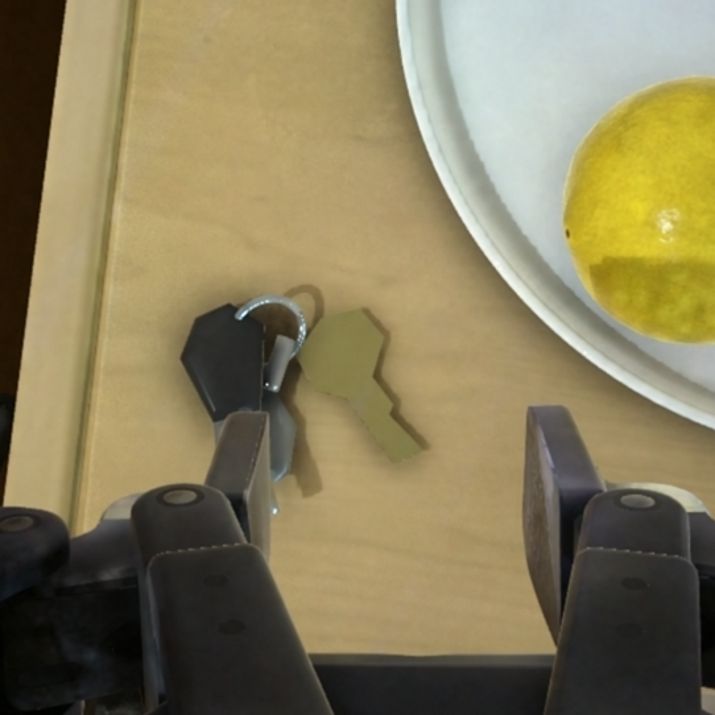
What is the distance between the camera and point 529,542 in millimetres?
172

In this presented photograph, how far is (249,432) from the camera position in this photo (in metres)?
0.167

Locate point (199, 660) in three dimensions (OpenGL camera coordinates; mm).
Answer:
(-13, -25, -93)

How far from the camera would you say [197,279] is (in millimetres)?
328

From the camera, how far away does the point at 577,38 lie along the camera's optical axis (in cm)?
33.5

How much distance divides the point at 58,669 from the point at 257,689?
49 mm

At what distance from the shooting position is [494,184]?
32.8cm

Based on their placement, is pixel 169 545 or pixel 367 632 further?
pixel 367 632

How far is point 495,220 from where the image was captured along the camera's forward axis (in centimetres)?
32.3

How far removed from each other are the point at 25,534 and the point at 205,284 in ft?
0.673

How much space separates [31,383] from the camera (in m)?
0.317

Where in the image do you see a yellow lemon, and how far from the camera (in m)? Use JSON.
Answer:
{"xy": [691, 219], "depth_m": 0.264}

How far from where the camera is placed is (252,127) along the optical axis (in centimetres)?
33.4

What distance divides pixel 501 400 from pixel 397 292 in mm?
44

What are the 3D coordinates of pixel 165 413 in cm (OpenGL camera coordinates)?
(-5.5, -1.6, -32.2)

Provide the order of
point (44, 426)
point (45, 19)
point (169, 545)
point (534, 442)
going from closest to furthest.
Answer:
point (169, 545)
point (534, 442)
point (44, 426)
point (45, 19)

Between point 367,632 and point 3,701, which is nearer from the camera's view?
point 3,701

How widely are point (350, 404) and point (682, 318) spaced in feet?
0.317
